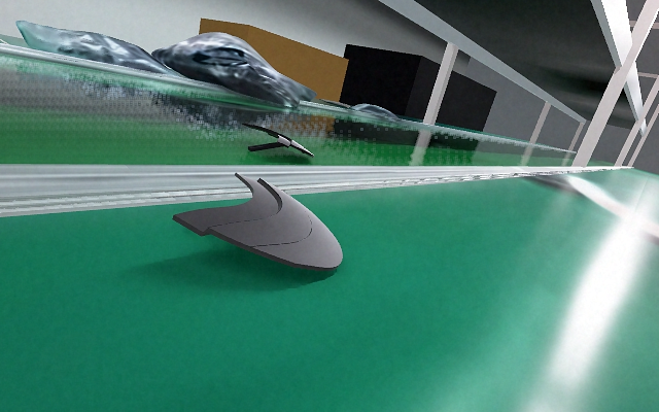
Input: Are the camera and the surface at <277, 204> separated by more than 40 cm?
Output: Nope
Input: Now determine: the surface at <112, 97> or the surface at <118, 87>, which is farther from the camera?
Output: Looks like the surface at <118, 87>.
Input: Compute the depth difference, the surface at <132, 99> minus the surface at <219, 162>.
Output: The gap is 18.3 cm.
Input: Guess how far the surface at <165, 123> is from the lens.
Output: Roughly 38.1 cm.
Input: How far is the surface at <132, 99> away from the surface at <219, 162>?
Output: Close to 26.8 cm.
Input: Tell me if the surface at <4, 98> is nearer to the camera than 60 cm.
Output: Yep
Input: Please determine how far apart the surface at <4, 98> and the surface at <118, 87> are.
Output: That's roughly 24.7 cm.
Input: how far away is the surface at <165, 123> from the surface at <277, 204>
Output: Roughly 27.2 cm.
